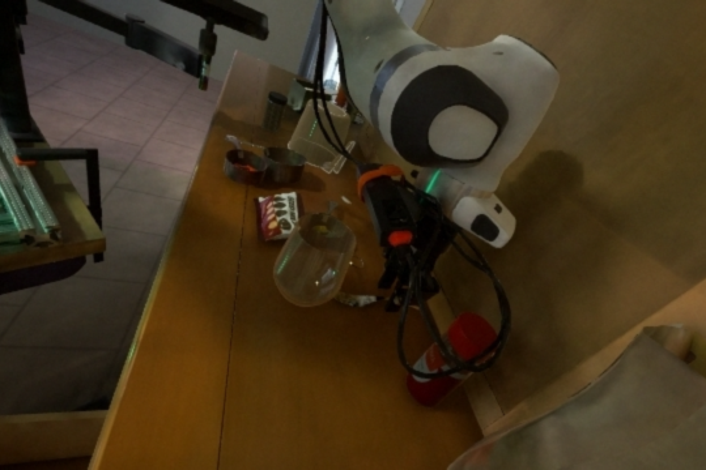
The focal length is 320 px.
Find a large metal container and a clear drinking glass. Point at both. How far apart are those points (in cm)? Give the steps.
Large metal container: at (289, 169), depth ≈ 60.9 cm
Clear drinking glass: at (326, 264), depth ≈ 36.8 cm
Difference in the image plane ≈ 19.8 cm
Depth difference = 60.9 − 36.8 = 24.1 cm
Total distance = √(difference in the image plane² + depth difference²) = √(19.8² + 24.1²) = 31.2 cm
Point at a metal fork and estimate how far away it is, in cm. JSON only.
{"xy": [365, 299], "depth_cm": 48.4}
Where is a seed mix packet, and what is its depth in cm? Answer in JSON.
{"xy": [279, 219], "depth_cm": 49.7}
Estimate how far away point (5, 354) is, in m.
0.93
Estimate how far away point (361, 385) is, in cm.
38.1
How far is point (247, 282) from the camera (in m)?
0.42
